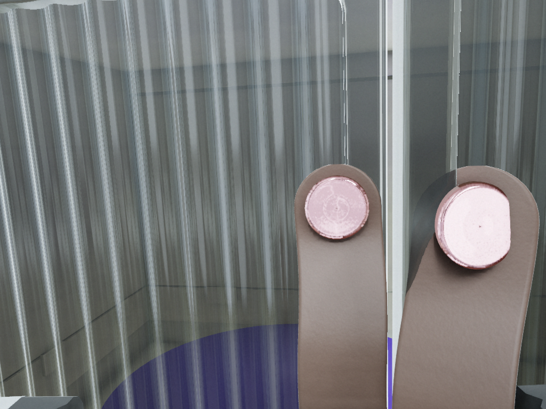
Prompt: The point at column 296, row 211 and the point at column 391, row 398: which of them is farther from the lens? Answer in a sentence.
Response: The farther one is the point at column 391, row 398.

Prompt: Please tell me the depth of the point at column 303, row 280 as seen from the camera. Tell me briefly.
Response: Looks like 111mm.

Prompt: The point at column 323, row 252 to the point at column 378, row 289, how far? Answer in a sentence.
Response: It's about 15mm.

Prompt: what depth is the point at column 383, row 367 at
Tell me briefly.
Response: About 102mm.

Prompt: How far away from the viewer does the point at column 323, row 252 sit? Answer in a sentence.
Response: I'd say 112mm.

